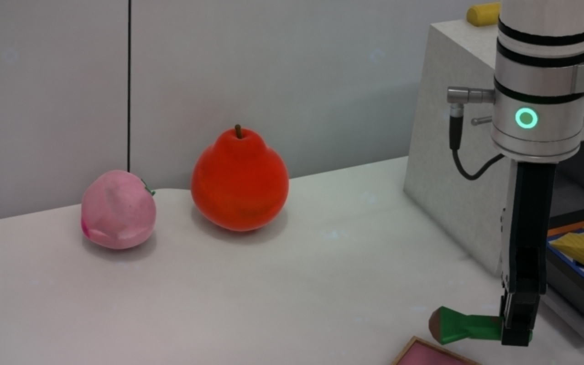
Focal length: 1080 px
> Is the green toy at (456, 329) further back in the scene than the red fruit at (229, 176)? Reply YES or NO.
NO
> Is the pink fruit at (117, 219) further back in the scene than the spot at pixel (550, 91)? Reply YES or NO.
YES
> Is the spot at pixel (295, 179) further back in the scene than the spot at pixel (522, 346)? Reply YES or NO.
YES
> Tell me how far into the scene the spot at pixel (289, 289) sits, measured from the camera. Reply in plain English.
I'd estimate 88.0 cm.
